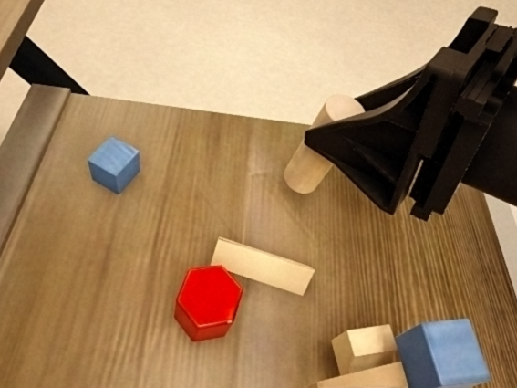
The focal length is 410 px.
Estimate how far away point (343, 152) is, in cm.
27.2
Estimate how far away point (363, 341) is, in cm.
24.5
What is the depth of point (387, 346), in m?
0.246
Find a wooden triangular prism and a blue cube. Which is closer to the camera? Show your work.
Wooden triangular prism: pixel (261, 271), depth ≈ 31.1 cm
Blue cube: pixel (439, 351), depth ≈ 20.2 cm
Depths: 20.2 < 31.1
Closer to the camera: blue cube
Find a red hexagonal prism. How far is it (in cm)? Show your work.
Pixel: (205, 313)
Edge pixels: (194, 342), (220, 264)
Apparent size = √((220 - 194)² + (342 - 264)²) = 82 px
Real size ≈ 5.6 cm
Depth = focal length · real size / apparent size = 410 · 5.6 / 82 = 28.0 cm
